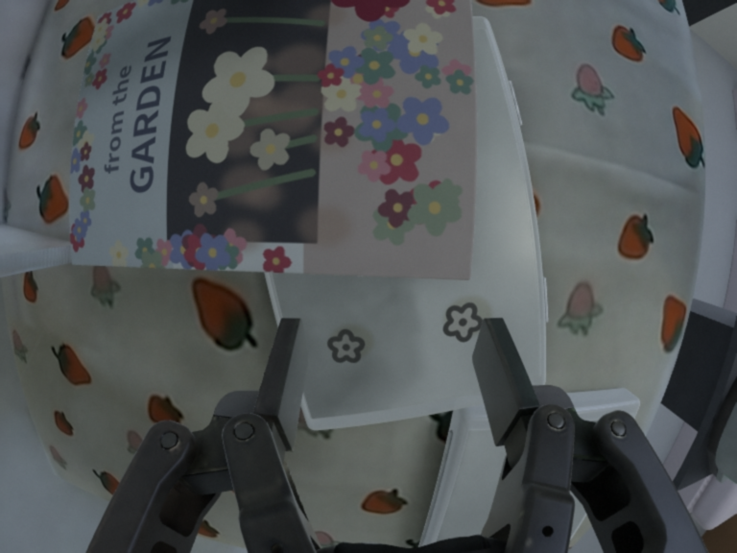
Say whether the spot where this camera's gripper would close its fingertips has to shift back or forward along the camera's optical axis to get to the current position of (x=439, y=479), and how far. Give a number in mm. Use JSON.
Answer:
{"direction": "forward", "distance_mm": 67}

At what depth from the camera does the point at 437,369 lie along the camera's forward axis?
0.16m

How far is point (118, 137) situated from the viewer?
0.324 feet

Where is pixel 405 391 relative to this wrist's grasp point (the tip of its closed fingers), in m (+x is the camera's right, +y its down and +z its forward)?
(0.010, 0.038, 0.044)

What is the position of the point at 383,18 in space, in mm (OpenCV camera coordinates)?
(5, -86, 90)

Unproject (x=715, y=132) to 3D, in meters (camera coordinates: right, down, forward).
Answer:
(1.416, -0.586, 0.749)

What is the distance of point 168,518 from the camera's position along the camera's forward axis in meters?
0.06

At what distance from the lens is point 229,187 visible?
0.334ft

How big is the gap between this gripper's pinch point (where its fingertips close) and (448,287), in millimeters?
46

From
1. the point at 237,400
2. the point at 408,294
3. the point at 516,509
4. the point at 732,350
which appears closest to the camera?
the point at 516,509

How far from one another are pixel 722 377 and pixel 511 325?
0.28 m

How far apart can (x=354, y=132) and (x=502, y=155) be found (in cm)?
7.8

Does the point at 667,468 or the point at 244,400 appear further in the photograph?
the point at 667,468

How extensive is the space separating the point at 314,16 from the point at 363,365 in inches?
5.87

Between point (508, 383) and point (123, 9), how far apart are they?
21.0 cm

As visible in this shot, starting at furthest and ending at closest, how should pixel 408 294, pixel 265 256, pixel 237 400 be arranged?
1. pixel 408 294
2. pixel 265 256
3. pixel 237 400

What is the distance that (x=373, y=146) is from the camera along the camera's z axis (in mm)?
98

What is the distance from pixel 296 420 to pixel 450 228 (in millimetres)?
76

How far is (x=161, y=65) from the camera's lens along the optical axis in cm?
9.4

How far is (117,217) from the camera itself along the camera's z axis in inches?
4.12

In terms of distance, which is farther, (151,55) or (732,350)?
(732,350)

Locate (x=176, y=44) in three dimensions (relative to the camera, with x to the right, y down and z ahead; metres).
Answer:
(-0.073, -0.088, 0.092)

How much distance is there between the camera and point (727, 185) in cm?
78.4

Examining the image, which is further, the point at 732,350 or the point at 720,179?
the point at 720,179

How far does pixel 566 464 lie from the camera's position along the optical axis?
0.06 m

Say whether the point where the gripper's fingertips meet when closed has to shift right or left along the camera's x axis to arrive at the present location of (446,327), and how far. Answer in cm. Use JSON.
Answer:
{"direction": "right", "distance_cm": 2.8}

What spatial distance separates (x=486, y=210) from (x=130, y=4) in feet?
0.63
